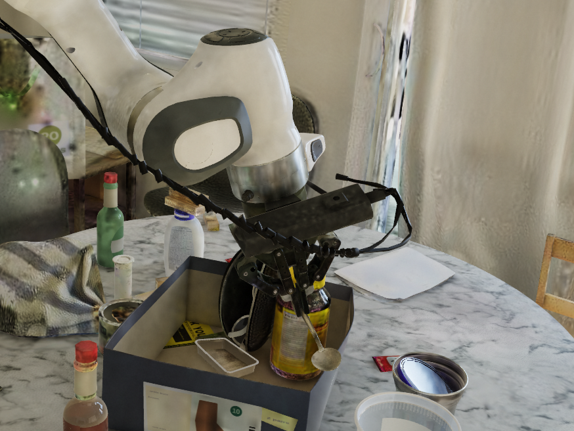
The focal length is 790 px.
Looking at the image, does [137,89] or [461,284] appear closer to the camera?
[137,89]

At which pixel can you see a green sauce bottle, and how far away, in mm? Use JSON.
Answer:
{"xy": [106, 228], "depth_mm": 1427}

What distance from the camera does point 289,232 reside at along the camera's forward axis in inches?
31.81

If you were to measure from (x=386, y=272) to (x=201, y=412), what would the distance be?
64.0 centimetres

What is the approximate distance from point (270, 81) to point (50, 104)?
2025 mm

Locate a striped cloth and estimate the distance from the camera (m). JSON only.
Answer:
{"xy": [8, 291], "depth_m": 1.206}

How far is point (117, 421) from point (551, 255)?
5.126 ft

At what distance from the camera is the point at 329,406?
3.645ft

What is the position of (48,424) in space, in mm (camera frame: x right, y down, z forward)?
(-308, 270, 1017)

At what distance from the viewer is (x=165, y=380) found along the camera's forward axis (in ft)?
3.181

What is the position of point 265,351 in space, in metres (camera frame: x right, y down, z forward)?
(-0.033, 0.212, 1.227)

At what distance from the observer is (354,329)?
1.324 meters

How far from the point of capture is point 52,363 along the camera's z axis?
45.21 inches

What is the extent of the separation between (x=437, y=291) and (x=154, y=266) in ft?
1.752

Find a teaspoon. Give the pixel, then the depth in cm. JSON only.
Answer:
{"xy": [333, 359], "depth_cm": 90.3}

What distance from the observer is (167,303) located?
119.5cm

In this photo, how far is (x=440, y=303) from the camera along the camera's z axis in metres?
1.445

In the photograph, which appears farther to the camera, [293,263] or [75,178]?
[75,178]

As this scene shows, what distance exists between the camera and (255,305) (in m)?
1.151

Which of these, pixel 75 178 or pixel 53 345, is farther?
pixel 75 178
